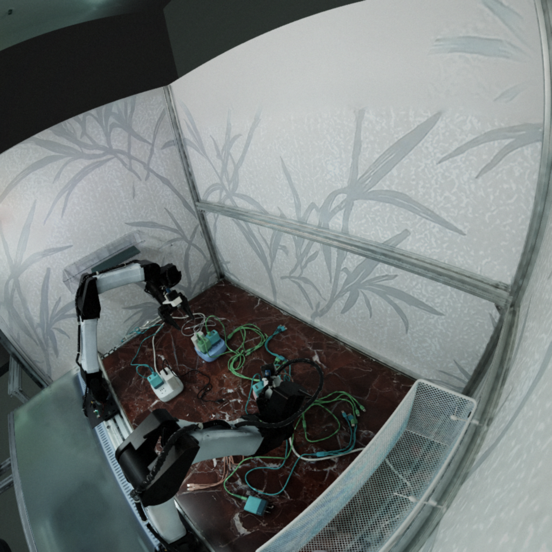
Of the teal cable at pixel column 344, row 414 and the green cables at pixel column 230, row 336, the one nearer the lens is the teal cable.
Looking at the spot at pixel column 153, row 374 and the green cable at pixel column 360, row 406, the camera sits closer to the green cable at pixel column 360, row 406.
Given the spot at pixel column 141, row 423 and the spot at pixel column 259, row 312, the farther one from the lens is the spot at pixel column 259, row 312.
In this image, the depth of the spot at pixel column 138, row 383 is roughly 90.3 cm.
